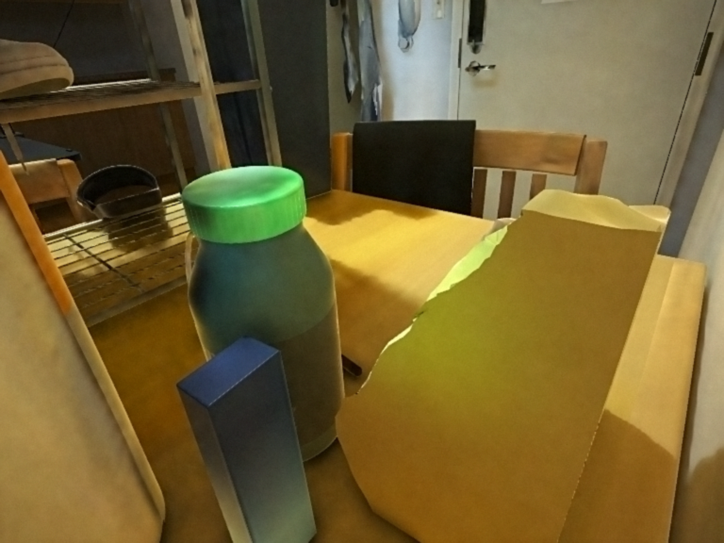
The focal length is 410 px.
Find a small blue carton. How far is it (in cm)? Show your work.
Position in the image: (240, 415)
Opposite edges: (200, 453), (296, 434)
Apparent size = √((296 - 200)² + (453 - 434)²) = 98 px
Real size ≈ 4.5 cm
Distance from the camera = focal length × real size / apparent size = 410 × 4.5 / 98 = 18.8 cm
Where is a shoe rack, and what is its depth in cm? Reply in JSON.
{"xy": [21, 111], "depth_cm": 34.5}
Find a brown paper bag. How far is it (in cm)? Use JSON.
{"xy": [462, 451], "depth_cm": 18.0}
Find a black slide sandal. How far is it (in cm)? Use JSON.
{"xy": [126, 172], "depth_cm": 73.9}
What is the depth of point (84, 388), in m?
0.186
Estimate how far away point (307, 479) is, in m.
0.279
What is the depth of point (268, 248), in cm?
21.3
